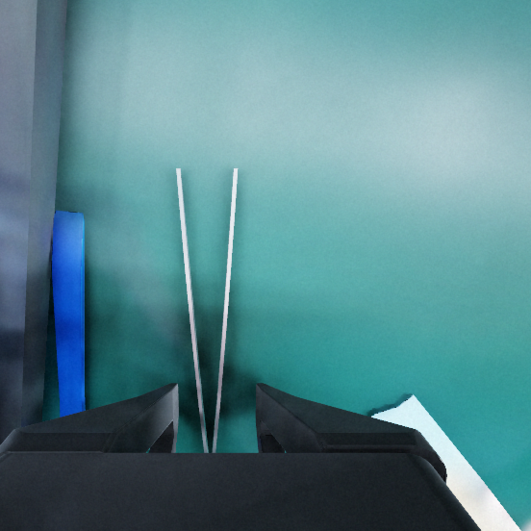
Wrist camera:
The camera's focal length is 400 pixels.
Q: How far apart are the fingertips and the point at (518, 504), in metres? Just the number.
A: 0.130
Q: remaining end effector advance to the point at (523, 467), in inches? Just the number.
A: 0.3
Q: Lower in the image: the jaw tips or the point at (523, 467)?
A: the point at (523, 467)
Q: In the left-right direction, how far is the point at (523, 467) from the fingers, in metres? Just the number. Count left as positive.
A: -0.117
